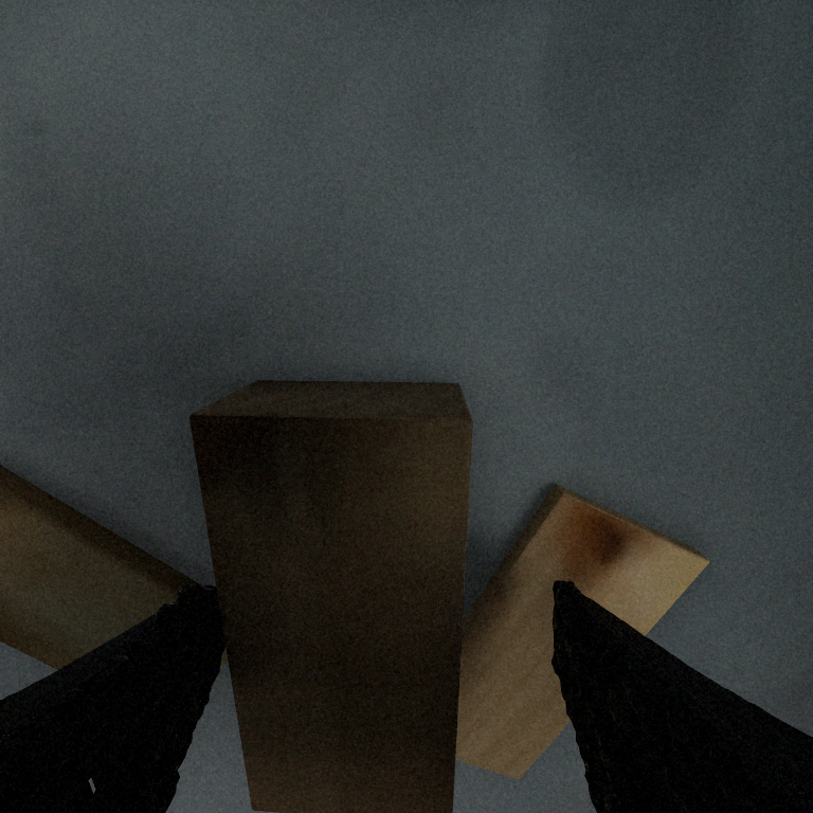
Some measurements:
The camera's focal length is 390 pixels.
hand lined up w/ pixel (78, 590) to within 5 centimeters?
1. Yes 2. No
2. No
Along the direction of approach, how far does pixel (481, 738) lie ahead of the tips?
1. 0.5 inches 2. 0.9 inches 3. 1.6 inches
1. 0.5 inches
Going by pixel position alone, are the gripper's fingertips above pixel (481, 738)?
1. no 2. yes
2. yes
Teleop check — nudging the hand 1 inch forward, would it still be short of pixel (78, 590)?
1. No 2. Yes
1. No
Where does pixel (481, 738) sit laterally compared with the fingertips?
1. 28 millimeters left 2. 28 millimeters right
2. 28 millimeters right
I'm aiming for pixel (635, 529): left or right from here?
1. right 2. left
1. right
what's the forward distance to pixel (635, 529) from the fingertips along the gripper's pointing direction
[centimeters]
1.5 centimeters.
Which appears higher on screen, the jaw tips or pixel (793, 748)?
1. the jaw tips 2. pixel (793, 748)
1. the jaw tips
